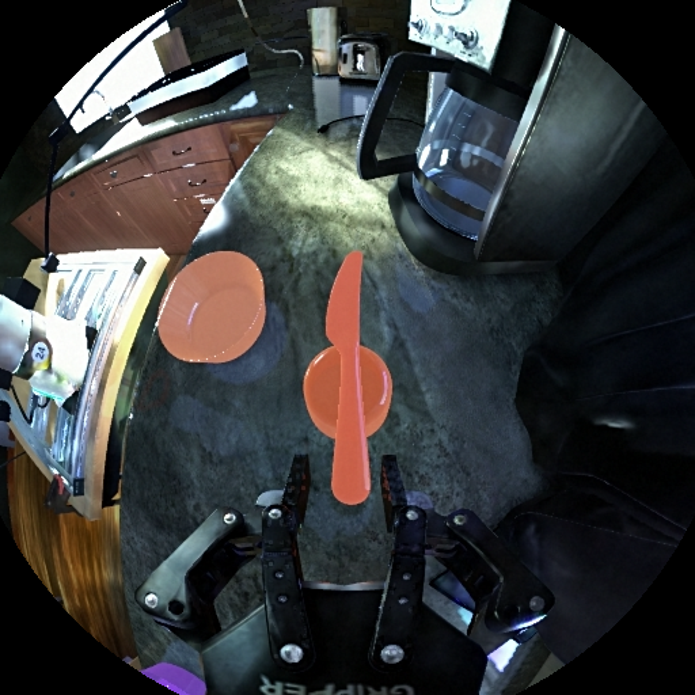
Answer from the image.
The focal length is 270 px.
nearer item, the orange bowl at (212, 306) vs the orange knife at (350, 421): the orange knife
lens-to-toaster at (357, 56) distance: 433 millimeters
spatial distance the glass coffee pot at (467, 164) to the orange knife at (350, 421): 234 millimeters
